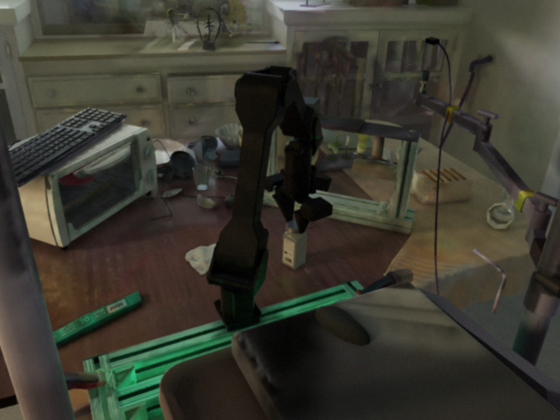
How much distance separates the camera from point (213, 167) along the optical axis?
1.630 metres

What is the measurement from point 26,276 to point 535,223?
68.7 centimetres

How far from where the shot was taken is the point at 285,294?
111.1cm

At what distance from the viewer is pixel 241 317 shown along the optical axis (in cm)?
84.7

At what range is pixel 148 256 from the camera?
1216mm

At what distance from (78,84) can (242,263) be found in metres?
2.154

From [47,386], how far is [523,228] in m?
1.310

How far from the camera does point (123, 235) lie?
1295 mm

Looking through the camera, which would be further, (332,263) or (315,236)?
(315,236)

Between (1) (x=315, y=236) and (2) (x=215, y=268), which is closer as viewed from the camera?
(2) (x=215, y=268)

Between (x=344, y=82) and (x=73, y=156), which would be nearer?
(x=73, y=156)

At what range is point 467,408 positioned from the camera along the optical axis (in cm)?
47.9

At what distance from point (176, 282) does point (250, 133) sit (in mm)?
481

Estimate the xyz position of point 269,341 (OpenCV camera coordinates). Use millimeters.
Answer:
(-11, 143, 551)

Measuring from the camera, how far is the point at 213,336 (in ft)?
2.758

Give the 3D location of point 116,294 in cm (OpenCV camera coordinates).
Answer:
(-35.0, 18.1, 109.3)

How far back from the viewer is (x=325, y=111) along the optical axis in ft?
9.175
